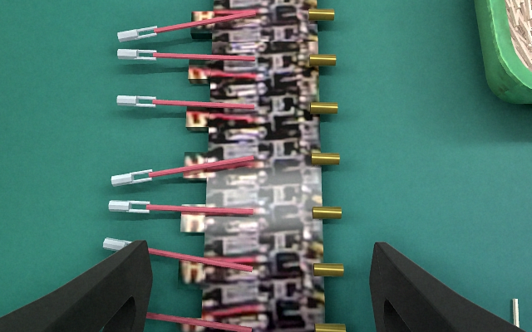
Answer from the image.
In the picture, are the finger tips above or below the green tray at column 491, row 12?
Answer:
below
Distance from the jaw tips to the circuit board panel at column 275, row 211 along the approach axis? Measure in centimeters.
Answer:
1.5 cm
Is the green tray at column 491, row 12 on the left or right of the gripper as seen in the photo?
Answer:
right
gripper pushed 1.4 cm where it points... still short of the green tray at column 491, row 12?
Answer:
yes
